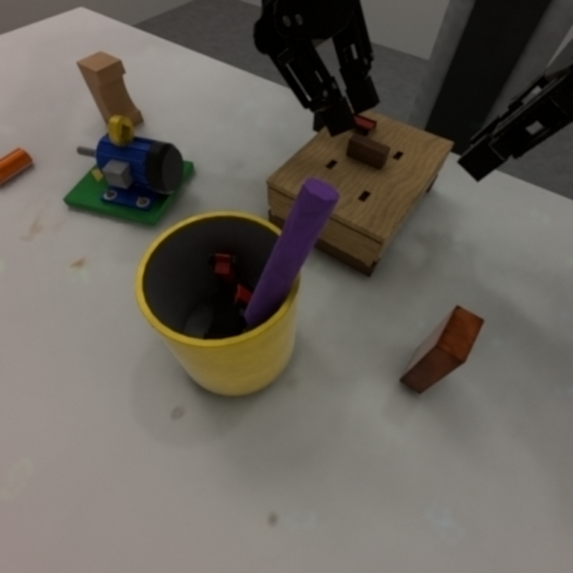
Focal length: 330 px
ok so the reddish brown wooden block at (444, 347) and the motor at (136, 167), which one is further away from the camera in this shot
A: the reddish brown wooden block
B: the motor
B: the motor
ok so the light wooden block at (107, 83) and pixel (248, 543), which one is further away from the camera in this shot
A: pixel (248, 543)
B: the light wooden block at (107, 83)
B: the light wooden block at (107, 83)
ok so pixel (279, 468) and the bedplate at (89, 191), which one is further away from the camera in this shot
A: pixel (279, 468)
B: the bedplate at (89, 191)
B: the bedplate at (89, 191)
ok so pixel (60, 231) and pixel (409, 484), which one is further away from the camera in this shot
A: pixel (409, 484)
B: pixel (60, 231)
B: pixel (60, 231)
ok so pixel (366, 169) and pixel (257, 552), which one is further away from the camera in this shot
A: pixel (366, 169)
B: pixel (257, 552)
A: pixel (366, 169)
Determine the distance from the light wooden block at (107, 83) to the reddish brown wooden block at (444, 347).
A: 54cm
B: 117cm
C: 79cm
D: 36cm
D: 36cm
